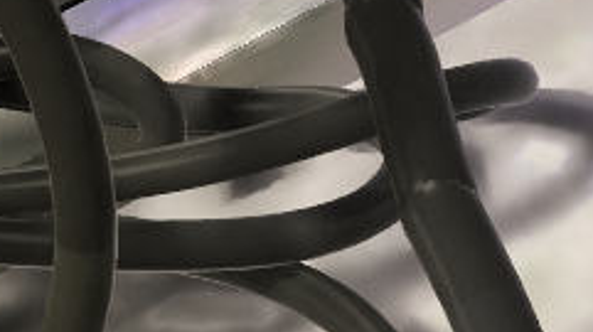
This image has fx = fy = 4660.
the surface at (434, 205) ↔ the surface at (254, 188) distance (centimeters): 11.5
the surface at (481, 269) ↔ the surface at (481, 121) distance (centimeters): 10.9
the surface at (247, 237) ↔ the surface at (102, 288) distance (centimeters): 7.4
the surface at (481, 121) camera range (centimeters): 64.3
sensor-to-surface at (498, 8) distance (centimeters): 66.9
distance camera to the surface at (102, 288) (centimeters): 52.6
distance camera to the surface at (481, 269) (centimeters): 53.6
